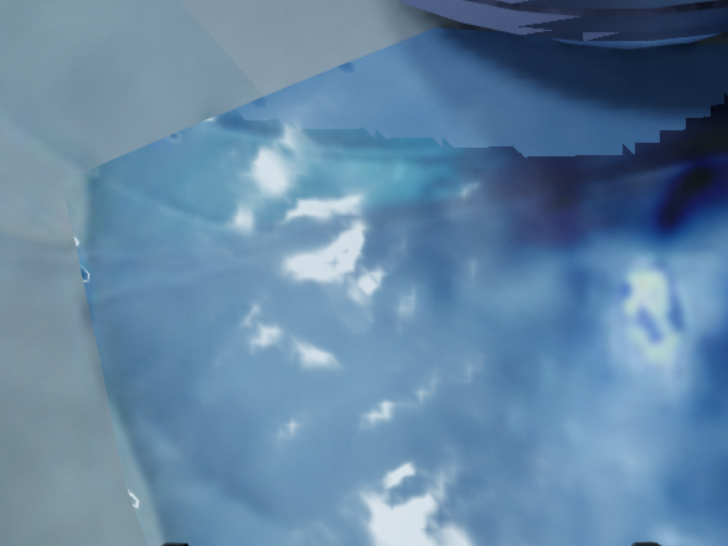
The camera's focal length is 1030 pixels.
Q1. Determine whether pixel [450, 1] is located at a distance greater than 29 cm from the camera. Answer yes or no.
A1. yes

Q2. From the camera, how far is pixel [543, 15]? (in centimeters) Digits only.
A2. 47.5

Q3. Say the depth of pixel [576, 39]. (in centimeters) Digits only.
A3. 49.0

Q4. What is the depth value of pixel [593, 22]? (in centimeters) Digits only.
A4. 47.2

